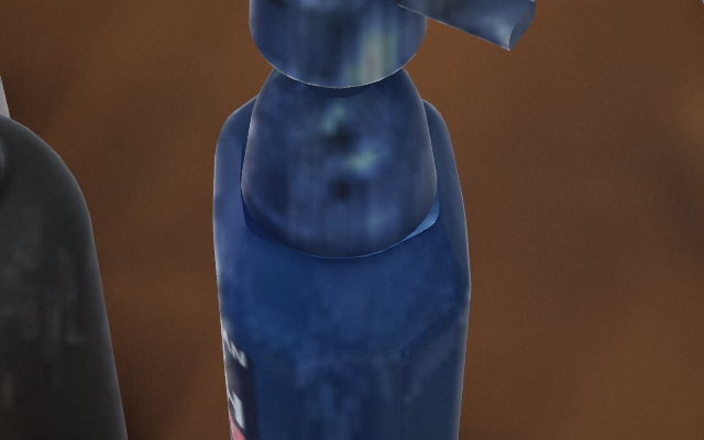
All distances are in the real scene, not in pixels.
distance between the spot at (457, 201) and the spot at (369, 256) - 2.7 centimetres
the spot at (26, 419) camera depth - 46.4 centimetres
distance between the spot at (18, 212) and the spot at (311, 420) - 9.7 centimetres
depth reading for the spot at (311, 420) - 38.2 centimetres
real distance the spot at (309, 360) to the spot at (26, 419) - 12.3 centimetres
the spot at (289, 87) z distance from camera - 35.7 centimetres
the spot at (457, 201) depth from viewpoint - 38.8 centimetres
